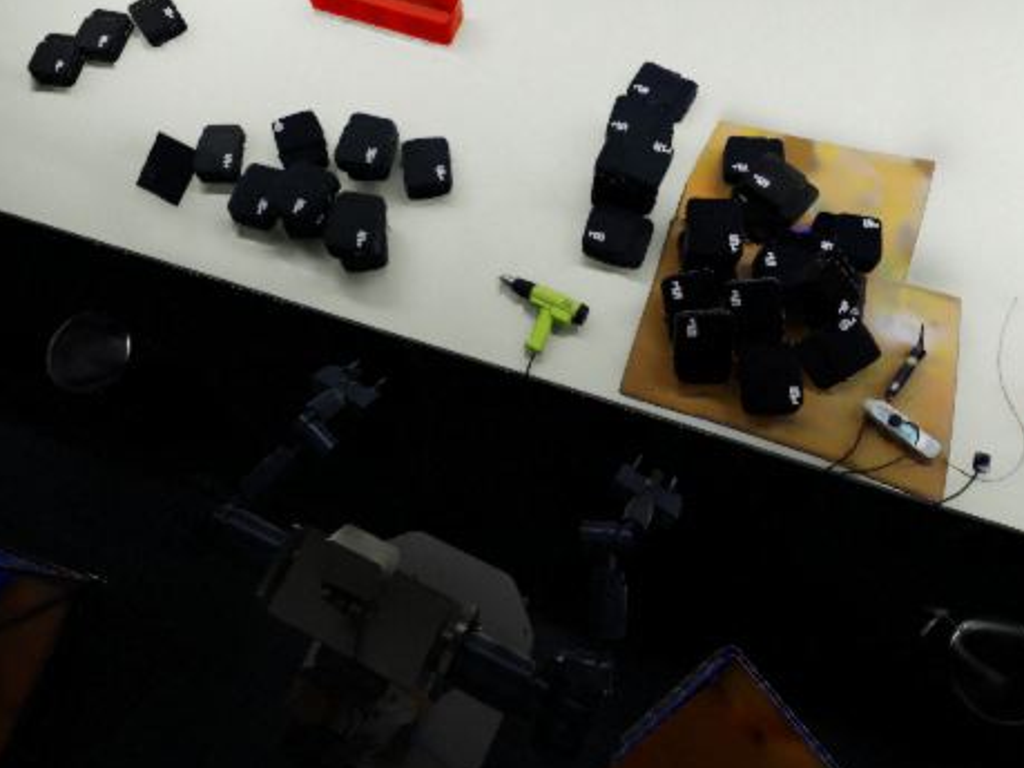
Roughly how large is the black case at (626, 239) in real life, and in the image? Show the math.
True size: about 18.2 cm
Opposite edges: (584, 226), (649, 247)
Apparent size = sqrt((649 - 584)^2 + (247 - 226)^2) = 68 px
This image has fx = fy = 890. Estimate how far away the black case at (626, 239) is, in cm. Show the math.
Distance = focal length * true size / apparent size = 890 * 18.2 / 68 = 238.2 cm
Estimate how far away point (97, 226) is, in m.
2.612
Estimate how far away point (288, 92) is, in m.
2.758
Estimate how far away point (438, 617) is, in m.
1.550
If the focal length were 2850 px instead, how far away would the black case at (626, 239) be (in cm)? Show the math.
Distance = focal length * true size / apparent size = 2850 * 18.2 / 68 = 762.8 cm
